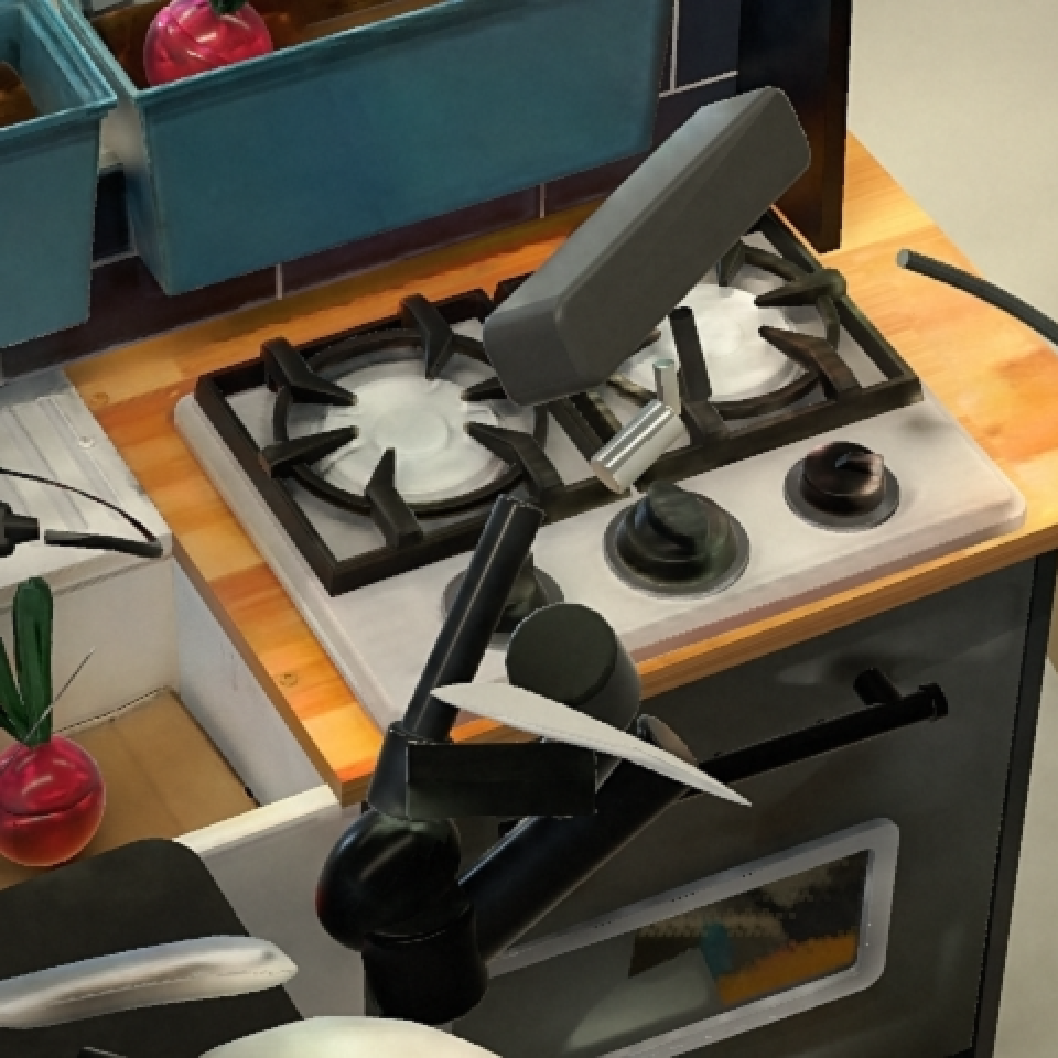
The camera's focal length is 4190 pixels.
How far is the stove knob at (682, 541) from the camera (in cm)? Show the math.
Real span ≈ 4.8 cm
Edges: (626, 513), (731, 566)
Span in pixels = √((731 − 626)² + (566 − 513)²) = 118 px
Depth = focal length × real span ÷ span in pixels = 4190 × 4.8 ÷ 118 = 170.4 cm
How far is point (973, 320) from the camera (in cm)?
185.6
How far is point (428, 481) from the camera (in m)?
1.731
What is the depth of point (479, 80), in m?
1.773
